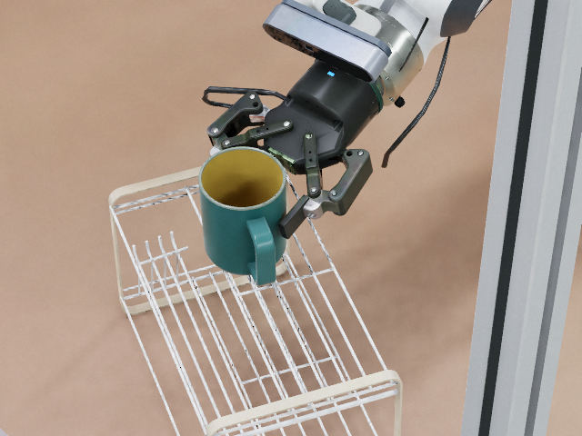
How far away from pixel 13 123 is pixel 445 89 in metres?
0.472

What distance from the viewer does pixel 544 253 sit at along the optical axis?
1.214 m

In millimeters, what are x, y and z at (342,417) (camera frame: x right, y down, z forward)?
(48, 185, 1979)

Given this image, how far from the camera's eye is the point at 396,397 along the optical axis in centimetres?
186.0

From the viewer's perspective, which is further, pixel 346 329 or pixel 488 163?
pixel 488 163

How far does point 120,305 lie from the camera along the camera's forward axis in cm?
212.5

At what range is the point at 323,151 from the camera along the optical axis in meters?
1.924

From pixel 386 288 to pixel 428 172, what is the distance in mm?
173

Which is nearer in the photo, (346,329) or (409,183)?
(346,329)

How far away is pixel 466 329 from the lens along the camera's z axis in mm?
2093

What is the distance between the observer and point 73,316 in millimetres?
2116

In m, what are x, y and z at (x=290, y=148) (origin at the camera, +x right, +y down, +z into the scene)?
(0.000, -0.063, 1.932)

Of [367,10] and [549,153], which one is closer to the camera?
[549,153]

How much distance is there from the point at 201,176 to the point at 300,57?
0.516 m

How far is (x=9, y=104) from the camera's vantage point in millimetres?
2335

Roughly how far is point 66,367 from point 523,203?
3.146ft

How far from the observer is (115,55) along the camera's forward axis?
94.04 inches

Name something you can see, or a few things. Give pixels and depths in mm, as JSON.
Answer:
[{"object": "teal mug", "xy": [236, 242], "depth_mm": 1894}]
